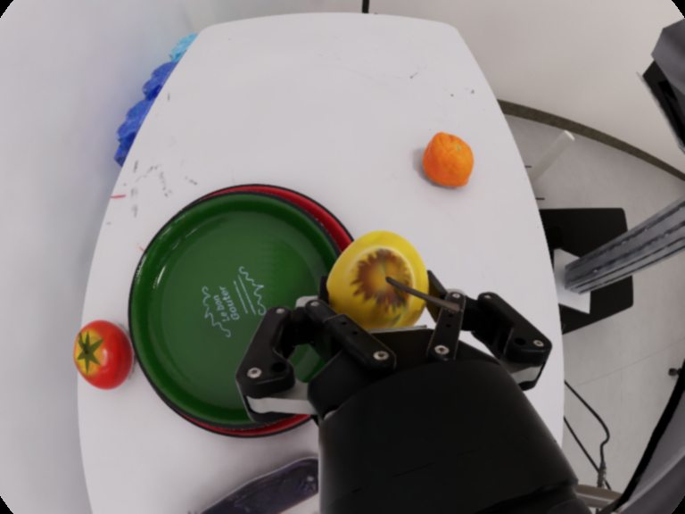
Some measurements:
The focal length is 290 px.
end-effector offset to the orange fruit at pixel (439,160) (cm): right 8.8, up 8.6, forward 11.7
